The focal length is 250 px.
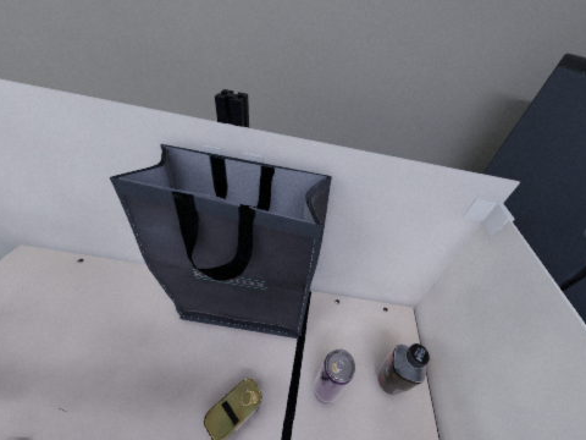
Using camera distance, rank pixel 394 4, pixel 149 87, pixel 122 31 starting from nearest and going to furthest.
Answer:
pixel 394 4, pixel 122 31, pixel 149 87

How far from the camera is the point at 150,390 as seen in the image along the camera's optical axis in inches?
21.08

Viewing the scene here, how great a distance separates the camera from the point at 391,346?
607 mm

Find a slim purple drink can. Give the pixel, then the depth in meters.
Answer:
(332, 367), 0.433 meters

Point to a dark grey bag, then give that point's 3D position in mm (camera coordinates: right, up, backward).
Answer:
(258, 275), at (-58, -100, -462)

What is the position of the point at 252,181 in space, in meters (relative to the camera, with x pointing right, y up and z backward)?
(-0.067, 0.068, -0.452)

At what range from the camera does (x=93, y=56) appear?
1.254 meters

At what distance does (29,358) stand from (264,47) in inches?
46.89

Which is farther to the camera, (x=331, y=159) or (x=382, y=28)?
(x=382, y=28)

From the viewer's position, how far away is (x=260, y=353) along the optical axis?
588 millimetres

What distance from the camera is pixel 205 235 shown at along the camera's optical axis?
1.344 feet

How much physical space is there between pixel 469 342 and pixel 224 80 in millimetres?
1329

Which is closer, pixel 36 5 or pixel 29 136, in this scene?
pixel 29 136

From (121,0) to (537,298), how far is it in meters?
1.602

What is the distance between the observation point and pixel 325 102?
1.165 metres

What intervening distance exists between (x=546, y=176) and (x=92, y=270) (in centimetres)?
126.3

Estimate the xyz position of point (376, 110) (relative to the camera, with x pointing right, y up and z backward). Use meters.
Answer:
(0.406, 0.521, -1.139)

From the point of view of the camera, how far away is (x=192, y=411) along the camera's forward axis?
20.12 inches

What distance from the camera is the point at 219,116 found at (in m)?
0.421

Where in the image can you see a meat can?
(238, 414)
